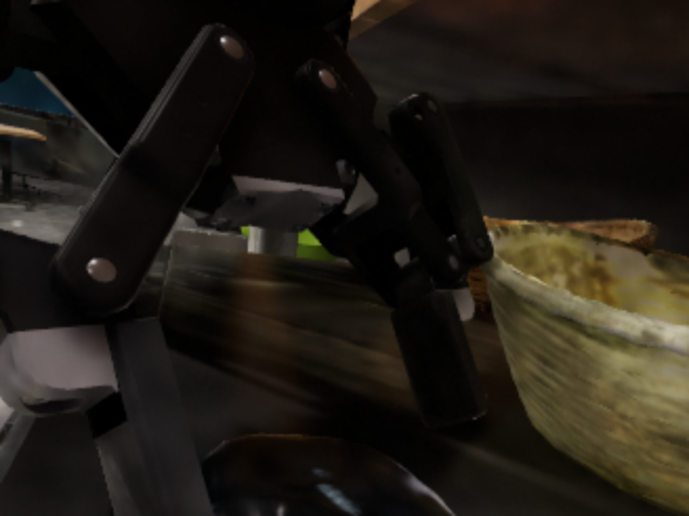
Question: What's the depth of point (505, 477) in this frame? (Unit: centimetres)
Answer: 15.3 cm

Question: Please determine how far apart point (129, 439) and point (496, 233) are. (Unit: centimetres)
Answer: 17.3 cm

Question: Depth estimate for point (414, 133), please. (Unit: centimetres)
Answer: 16.5 cm

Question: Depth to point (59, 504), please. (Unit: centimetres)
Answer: 12.9 cm

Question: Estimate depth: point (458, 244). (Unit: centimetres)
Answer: 16.0 cm

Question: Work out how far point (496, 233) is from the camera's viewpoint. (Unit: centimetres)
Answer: 21.8 cm

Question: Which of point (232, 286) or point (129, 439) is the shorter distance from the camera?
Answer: point (129, 439)

